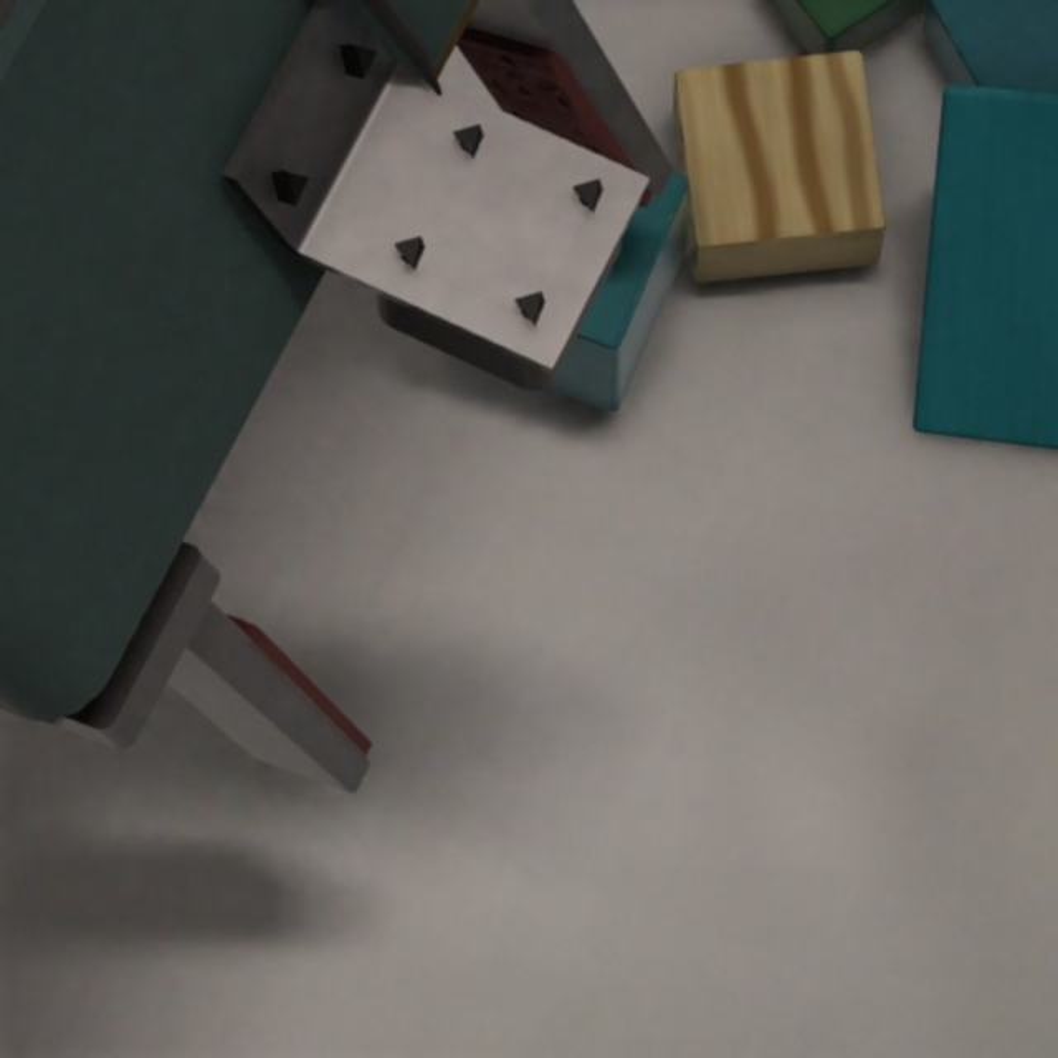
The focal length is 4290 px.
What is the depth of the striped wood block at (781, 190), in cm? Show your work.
Actual size ≈ 3.3 cm
Edge pixels: (768, 59), (790, 272)
Apparent size = √((790 - 768)² + (272 - 59)²) = 214 px
Depth = focal length × actual size / apparent size = 4290 × 3.3 / 214 = 66.2 cm
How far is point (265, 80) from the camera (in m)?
0.504
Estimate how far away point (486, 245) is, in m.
0.514
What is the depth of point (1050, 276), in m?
0.642
